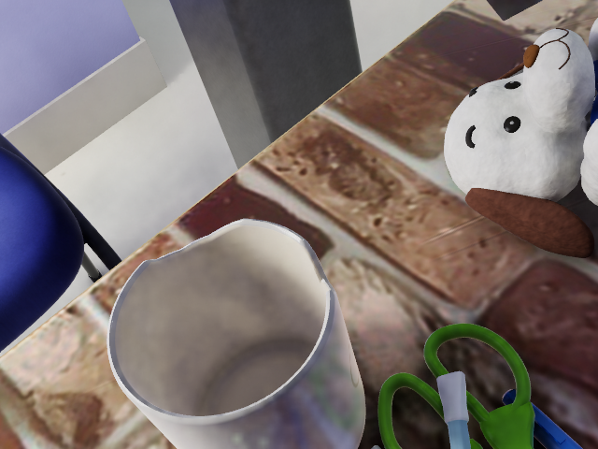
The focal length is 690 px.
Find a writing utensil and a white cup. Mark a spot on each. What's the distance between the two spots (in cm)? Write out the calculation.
Writing utensil: at (456, 427), depth ≈ 24.6 cm
White cup: at (212, 326), depth ≈ 28.6 cm
Offset across the image ≈ 9.7 cm
Depth offset = 28.6 - 24.6 = 4.0 cm
Straight-line distance = sqrt(offset across the image^2 + depth offset^2) = sqrt(9.7^2 + 4.0^2) = 10.5 cm
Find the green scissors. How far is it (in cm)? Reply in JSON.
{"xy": [506, 433], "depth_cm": 25.3}
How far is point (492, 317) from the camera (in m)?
0.301
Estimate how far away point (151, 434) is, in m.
0.300
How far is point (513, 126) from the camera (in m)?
0.297
